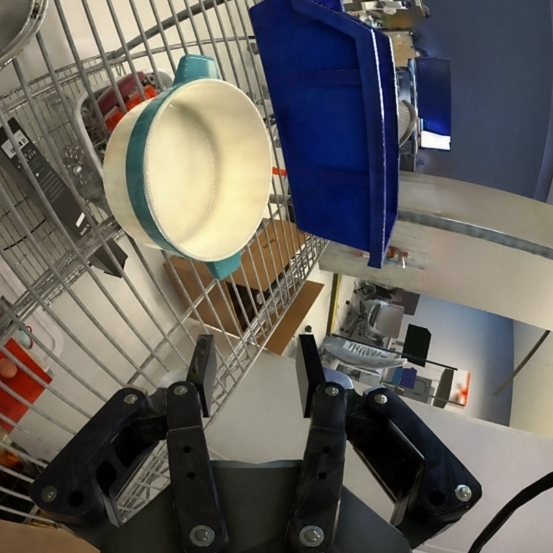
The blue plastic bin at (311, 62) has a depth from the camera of 24.5 cm.
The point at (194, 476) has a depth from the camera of 6.3 cm.
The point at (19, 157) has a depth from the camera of 10.7 cm.
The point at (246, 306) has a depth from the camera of 119.7 cm.
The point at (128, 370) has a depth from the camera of 101.8 cm.
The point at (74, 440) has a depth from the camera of 6.7 cm.
